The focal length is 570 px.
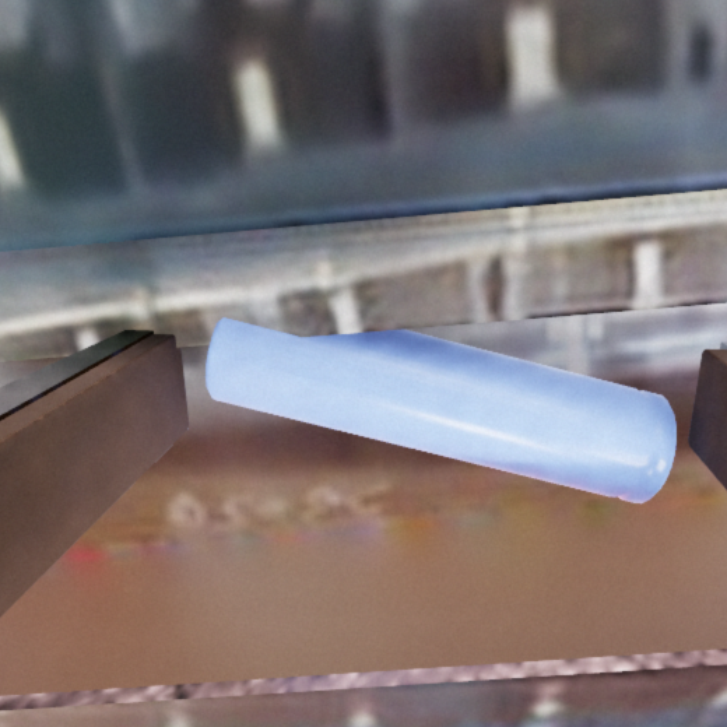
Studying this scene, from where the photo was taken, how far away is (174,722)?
2.78 inches

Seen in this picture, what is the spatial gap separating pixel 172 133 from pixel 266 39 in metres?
0.012

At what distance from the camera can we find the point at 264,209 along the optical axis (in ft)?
0.186

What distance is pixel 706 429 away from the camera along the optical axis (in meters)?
0.073

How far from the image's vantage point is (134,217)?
0.193 ft

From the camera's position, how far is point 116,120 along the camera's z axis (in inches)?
2.21

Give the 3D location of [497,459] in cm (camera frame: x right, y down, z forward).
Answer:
(2.0, 1.3, 8.2)

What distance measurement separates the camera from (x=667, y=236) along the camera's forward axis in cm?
6.9

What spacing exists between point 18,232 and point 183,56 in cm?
2.4

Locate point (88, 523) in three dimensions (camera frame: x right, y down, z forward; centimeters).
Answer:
(-2.8, 1.7, 6.8)

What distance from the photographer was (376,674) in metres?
0.067

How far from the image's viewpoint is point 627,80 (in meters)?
0.047

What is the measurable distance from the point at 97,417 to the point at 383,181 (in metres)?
0.041

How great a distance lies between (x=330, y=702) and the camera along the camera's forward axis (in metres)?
0.067

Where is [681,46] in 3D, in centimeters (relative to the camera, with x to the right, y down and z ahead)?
(2.8, -2.8, 4.6)
